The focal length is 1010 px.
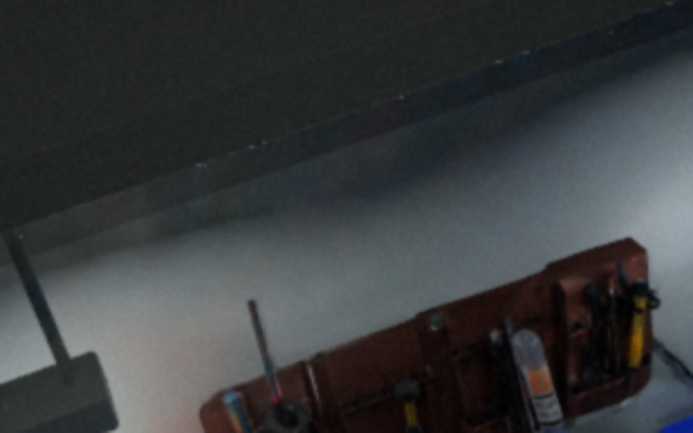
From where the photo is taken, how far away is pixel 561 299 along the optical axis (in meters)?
0.76

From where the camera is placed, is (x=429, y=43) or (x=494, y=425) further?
(x=494, y=425)

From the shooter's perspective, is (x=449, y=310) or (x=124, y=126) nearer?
(x=124, y=126)

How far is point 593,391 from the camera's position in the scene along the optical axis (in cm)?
82.1

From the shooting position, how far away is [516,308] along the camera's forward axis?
761mm

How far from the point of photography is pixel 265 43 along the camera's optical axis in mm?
294

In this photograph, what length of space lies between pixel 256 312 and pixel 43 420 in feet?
0.95

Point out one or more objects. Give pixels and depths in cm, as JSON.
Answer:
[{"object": "flux syringe", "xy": [541, 400], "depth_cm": 77.8}]

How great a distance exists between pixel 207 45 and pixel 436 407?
0.53 metres

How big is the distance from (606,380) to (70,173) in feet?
2.04

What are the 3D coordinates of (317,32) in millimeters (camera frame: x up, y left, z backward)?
(53, 9, -294)

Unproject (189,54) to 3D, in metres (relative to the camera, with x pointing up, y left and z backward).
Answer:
(0.048, 0.047, -0.298)

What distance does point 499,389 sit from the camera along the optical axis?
2.552 feet

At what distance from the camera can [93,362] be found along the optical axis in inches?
16.66

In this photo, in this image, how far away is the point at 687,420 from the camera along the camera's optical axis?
2.896 feet

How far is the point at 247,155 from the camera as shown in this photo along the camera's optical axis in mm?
628

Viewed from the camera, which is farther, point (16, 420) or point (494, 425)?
point (494, 425)

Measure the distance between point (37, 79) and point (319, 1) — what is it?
0.297 ft
